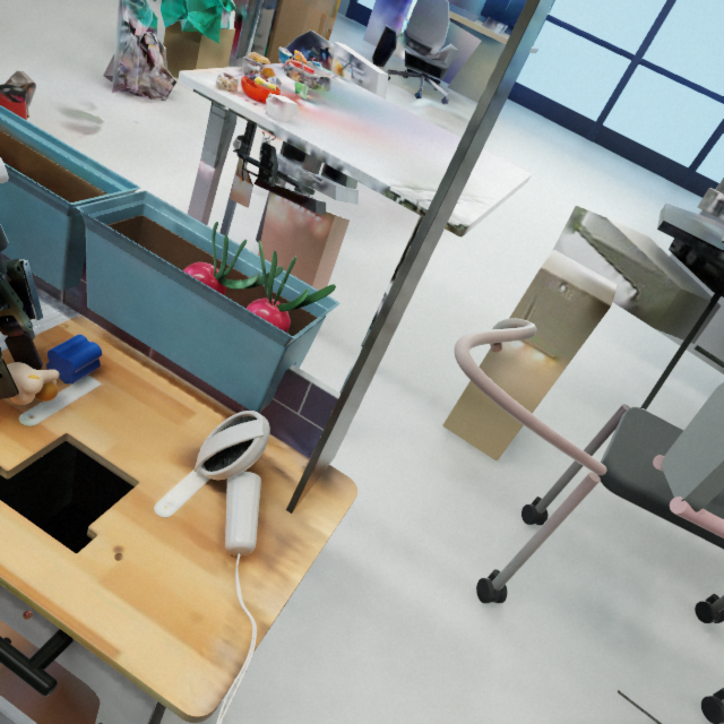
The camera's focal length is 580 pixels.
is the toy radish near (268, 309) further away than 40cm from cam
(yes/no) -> yes
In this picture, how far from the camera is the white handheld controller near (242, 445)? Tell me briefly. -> Roughly 56.3cm from the viewpoint.
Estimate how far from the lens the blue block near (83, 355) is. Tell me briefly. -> Around 61.2cm.
